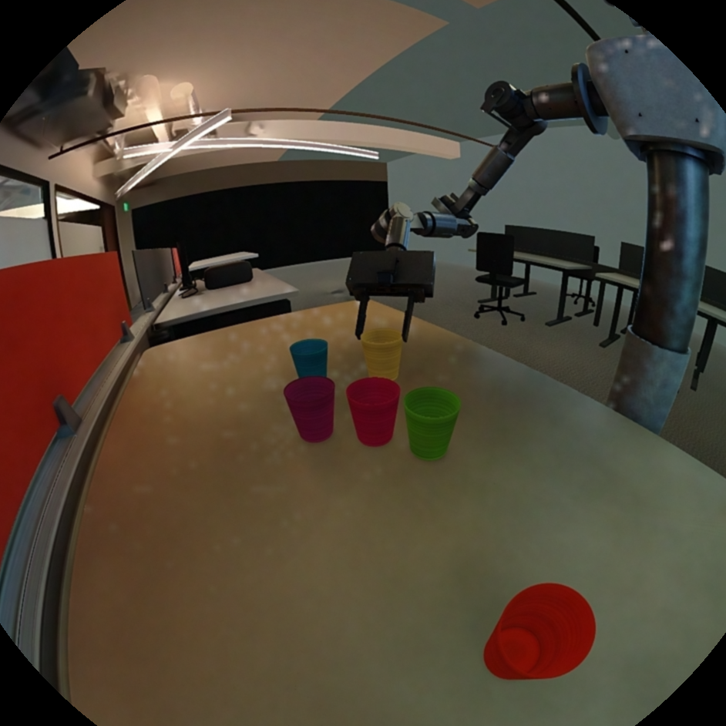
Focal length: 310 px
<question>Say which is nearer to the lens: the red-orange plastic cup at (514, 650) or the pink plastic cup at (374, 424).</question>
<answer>the red-orange plastic cup</answer>
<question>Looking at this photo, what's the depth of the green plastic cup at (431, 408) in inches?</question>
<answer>16.9 inches</answer>
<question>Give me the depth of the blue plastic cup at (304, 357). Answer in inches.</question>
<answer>22.0 inches</answer>
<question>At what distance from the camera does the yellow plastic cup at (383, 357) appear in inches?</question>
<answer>20.4 inches</answer>
